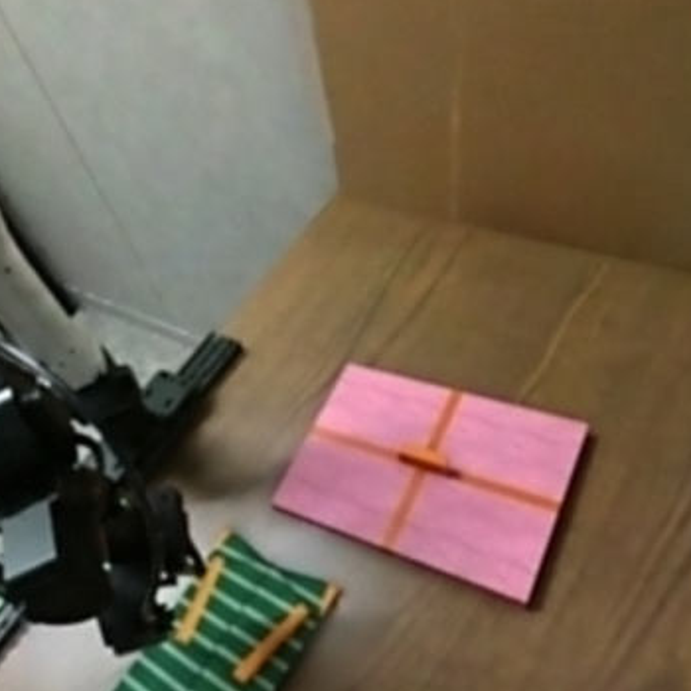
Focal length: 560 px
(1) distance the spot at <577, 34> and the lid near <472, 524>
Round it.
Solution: 54 centimeters
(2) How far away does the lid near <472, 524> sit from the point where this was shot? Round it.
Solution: 61 centimeters
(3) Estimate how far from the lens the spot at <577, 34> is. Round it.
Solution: 73 centimeters
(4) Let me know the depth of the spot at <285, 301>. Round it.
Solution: 92 centimeters
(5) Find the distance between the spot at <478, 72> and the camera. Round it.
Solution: 81 centimeters
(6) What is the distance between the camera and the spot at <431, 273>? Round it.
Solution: 91 centimeters
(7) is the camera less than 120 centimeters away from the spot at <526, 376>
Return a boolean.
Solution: True
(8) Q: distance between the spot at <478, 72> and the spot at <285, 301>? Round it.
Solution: 38 centimeters
